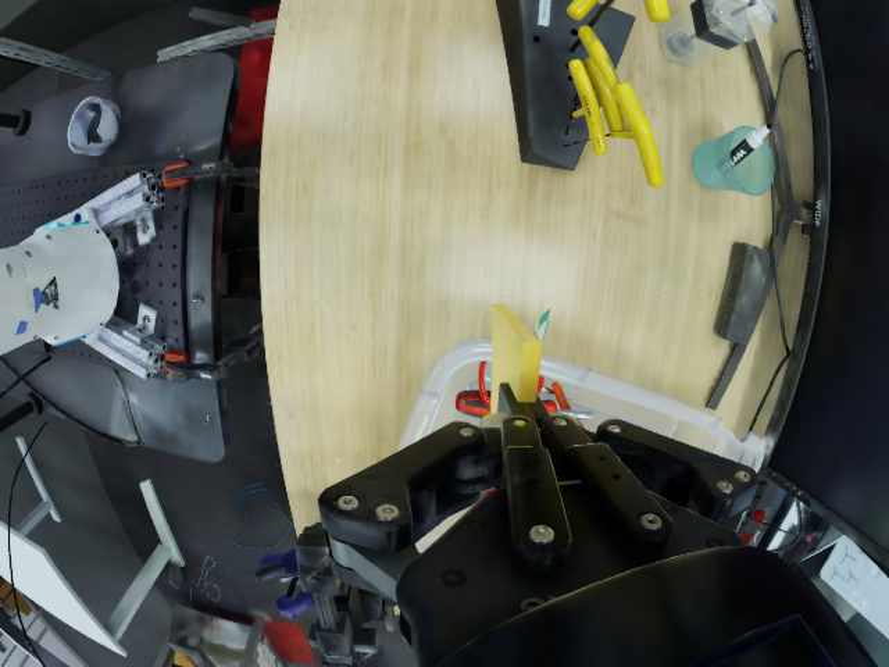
sideways move needed to align with the yellow hex key at (595, 74)? (Unit: cm) Reply in plain English.
Answer:
I need to move sideways to line up with the yellow hex key at (595, 74), and the move is 8.3 cm right.
What distance along the pointing axis separates the jaws from the yellow hex key at (595, 74)? (Unit: cm) Reply in plain English.
Answer:
For the fingertips to be even with the yellow hex key at (595, 74), the arm must advance 11.8 cm.
how far up or down should you move the gripper, in its own frame, to line up on the yellow hex key at (595, 74)? (Unit: cm) Reply in plain English.
Answer:
The up/down move of the end effector in its own frame that lines it up with the yellow hex key at (595, 74) is 20.4 cm up.
